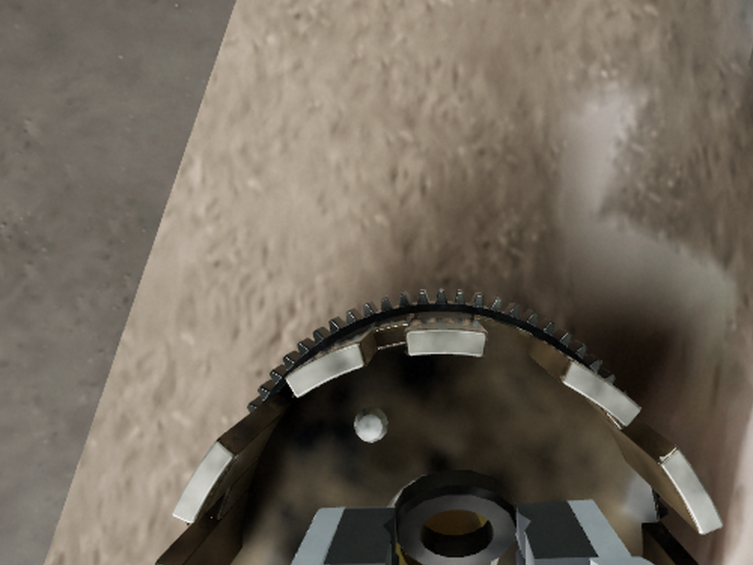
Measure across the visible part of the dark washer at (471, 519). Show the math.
Actual span: about 2.2 cm
Edges: (396, 519), (516, 519)
Span in the image = 516 - 396 = 120 px
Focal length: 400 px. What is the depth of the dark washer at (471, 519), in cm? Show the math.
Depth = focal length * actual span / span in the image = 400 * 2.2 / 120 = 7.3 cm
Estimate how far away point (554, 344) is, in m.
0.106
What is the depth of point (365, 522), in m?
0.070
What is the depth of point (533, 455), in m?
0.098
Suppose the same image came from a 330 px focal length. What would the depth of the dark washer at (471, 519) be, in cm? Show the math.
Depth = focal length * actual span / span in the image = 330 * 2.2 / 120 = 6.1 cm
